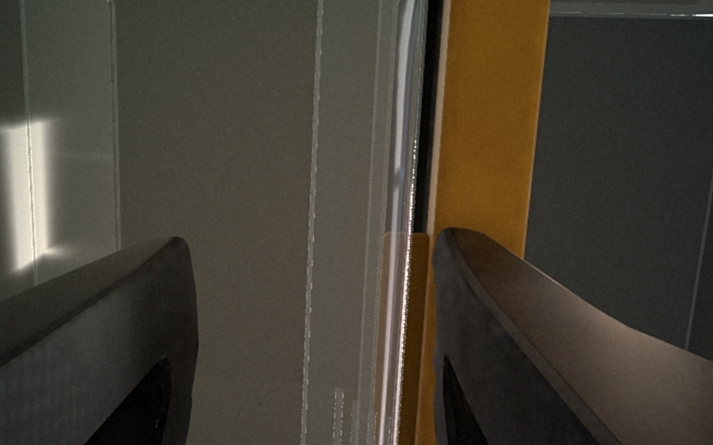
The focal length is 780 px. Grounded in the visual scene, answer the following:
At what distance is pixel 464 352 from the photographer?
0.207 ft

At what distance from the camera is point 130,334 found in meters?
0.06

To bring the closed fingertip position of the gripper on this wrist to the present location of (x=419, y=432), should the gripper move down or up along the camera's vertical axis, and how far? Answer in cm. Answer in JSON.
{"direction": "down", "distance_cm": 2.1}

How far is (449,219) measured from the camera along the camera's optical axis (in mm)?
94

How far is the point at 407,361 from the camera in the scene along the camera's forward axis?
0.341ft

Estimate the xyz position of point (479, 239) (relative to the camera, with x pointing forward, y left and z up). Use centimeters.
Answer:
(7.9, -1.3, -0.2)

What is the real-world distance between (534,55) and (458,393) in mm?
40

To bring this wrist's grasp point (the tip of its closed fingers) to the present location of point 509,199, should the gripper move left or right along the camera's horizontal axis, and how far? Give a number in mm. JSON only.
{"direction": "right", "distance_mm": 23}

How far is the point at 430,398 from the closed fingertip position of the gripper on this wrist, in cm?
2.4

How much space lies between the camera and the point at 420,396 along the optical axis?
102 mm

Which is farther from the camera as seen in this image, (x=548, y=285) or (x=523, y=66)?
(x=523, y=66)

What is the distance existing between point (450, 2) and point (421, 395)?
0.05 m

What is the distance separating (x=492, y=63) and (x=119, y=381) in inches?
2.12

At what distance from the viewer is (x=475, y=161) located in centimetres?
9.2

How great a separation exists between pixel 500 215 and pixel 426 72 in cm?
13.5

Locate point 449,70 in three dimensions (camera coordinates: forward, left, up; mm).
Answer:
(90, -11, 18)

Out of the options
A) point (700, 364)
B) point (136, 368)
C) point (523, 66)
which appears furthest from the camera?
point (523, 66)

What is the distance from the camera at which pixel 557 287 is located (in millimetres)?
61

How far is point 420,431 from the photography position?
3.99 inches

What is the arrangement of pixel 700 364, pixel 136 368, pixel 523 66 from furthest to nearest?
pixel 523 66 → pixel 136 368 → pixel 700 364

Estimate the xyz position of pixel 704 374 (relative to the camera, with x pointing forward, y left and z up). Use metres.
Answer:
(0.042, -0.019, -0.008)

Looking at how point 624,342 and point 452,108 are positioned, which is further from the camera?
point 452,108

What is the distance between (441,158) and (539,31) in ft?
0.06

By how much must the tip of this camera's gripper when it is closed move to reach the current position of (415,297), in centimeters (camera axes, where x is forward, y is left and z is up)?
(1.4, -1.3, -0.3)

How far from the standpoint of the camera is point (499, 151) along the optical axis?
92 mm

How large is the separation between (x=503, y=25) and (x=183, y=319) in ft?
0.16

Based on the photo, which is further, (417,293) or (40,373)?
(417,293)
